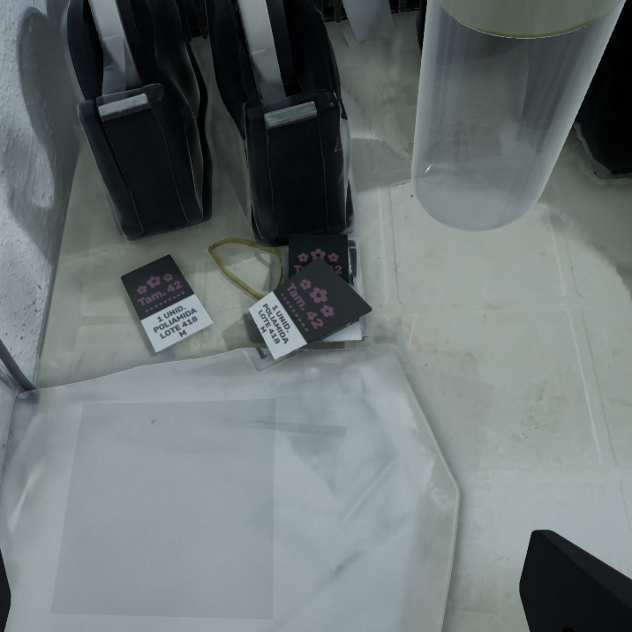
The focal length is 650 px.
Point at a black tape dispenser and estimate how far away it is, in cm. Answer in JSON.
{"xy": [166, 169], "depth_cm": 41.8}
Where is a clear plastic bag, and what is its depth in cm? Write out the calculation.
Position in the image: (178, 481)
Edge pixels: (161, 615), (167, 402)
Span in the image = sqrt((167 - 161)^2 + (615 - 402)^2) = 213 px
Real span: about 11.9 cm
Depth = focal length * real span / span in the image = 650 * 11.9 / 213 = 36.3 cm
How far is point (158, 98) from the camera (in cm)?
36.7
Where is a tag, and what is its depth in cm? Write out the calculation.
Position in the image: (311, 304)
Edge pixels: (258, 329), (346, 283)
Span in the image = sqrt((346 - 258)^2 + (329 - 283)^2) = 99 px
Real span: about 6.2 cm
Depth = focal length * real span / span in the image = 650 * 6.2 / 99 = 40.7 cm
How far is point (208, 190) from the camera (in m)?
0.471
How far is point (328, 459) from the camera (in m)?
0.358
